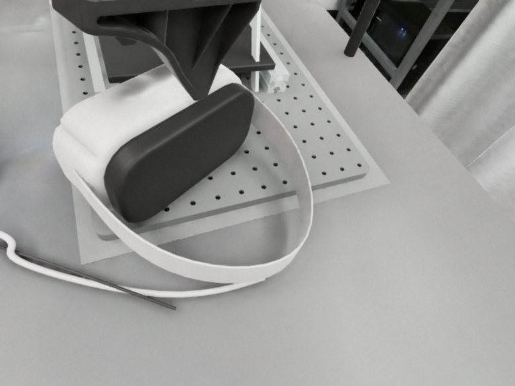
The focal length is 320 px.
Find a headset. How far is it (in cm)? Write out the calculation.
Position in the image: (143, 122)
Edges: (119, 84), (277, 272)
Apparent size = √((277 - 119)² + (272 - 84)²) = 246 px
Real size ≈ 19.4 cm
Distance from the camera = focal length × real size / apparent size = 320 × 19.4 / 246 = 25.2 cm
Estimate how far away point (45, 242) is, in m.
0.28
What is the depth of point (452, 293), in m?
0.32
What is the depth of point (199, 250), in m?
0.30
